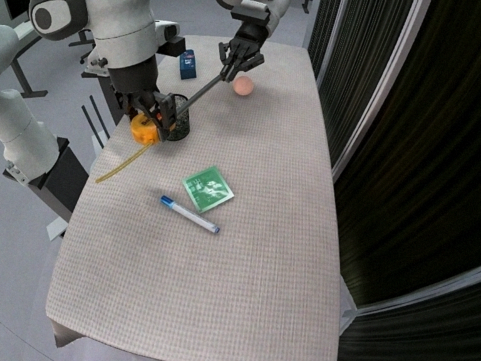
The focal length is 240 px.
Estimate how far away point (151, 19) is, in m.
0.249
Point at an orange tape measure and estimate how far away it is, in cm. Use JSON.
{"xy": [145, 136], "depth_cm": 38.7}
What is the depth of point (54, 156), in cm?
51.9
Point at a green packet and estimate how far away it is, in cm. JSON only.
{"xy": [200, 185], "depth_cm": 52.2}
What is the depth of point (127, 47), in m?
0.246
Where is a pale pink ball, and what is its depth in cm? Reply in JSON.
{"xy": [242, 88], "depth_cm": 67.8}
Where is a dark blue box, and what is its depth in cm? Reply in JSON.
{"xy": [189, 64], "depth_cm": 74.9}
